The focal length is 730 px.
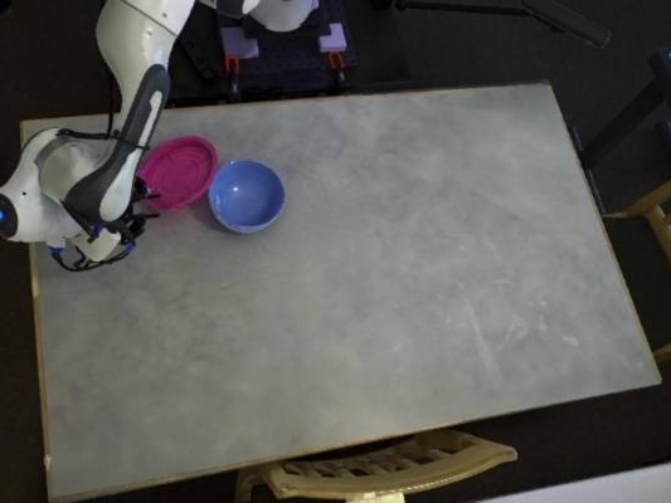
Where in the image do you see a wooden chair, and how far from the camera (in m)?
(656, 316), 1.924 m

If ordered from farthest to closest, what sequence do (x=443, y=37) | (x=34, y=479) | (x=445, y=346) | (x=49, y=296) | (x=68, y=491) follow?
1. (x=443, y=37)
2. (x=34, y=479)
3. (x=445, y=346)
4. (x=49, y=296)
5. (x=68, y=491)

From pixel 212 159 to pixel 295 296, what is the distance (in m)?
0.318

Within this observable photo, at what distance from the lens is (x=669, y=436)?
2308mm

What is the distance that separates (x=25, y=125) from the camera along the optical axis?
146.1 centimetres

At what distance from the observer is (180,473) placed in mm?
1267

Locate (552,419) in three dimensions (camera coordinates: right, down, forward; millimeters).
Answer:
(664, 516, 2253)

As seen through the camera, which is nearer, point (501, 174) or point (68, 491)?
point (68, 491)

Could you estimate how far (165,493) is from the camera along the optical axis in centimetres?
195.1

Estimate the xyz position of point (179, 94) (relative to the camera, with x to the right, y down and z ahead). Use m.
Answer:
(-0.341, -0.342, 1.587)

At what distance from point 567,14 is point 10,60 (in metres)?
1.808

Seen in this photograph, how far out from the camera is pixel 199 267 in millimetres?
1419

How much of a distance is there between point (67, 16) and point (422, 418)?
1.887 metres

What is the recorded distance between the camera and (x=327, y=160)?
5.150 feet

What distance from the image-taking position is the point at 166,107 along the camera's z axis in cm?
240.6

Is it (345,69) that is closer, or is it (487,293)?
(487,293)

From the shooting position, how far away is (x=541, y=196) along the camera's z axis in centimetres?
164.3

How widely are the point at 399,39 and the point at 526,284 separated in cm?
67.1

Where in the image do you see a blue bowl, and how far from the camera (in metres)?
(243, 194), 1.491 metres
